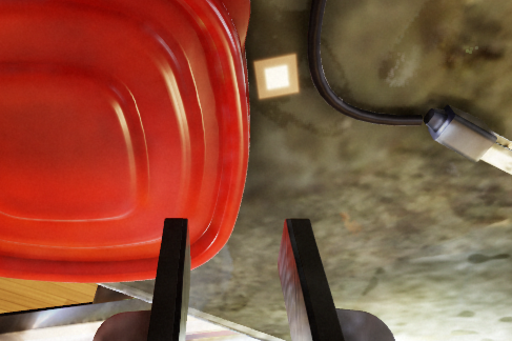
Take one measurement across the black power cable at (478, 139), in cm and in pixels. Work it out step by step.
Real size ≈ 1.4 cm
Edge pixels: (468, 158), (487, 125)
Apparent size = √((487 − 468)² + (158 − 125)²) = 38 px
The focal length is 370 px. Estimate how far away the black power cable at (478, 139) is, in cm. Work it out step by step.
Depth = focal length × real size / apparent size = 370 × 1.4 / 38 = 13.6 cm
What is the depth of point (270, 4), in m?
0.123
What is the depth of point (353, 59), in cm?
13.4
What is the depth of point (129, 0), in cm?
11.9
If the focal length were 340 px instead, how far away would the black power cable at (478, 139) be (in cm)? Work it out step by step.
Depth = focal length × real size / apparent size = 340 × 1.4 / 38 = 12.5 cm
